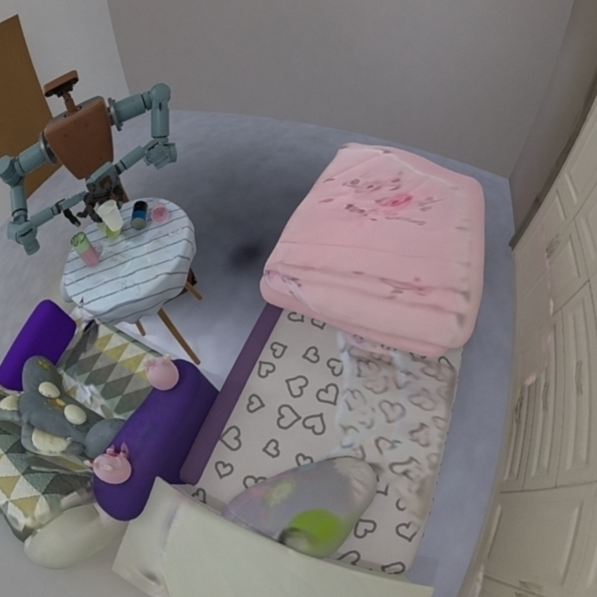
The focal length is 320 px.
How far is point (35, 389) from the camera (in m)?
0.842
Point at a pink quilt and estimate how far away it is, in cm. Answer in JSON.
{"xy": [397, 255], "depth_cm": 130.7}
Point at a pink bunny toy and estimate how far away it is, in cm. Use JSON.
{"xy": [109, 467], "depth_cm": 62.3}
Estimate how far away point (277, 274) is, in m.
1.253
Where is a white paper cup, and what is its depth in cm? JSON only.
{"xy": [107, 208], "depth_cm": 89.7}
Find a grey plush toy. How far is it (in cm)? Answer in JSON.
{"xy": [44, 427], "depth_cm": 70.7}
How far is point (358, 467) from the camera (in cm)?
96.6
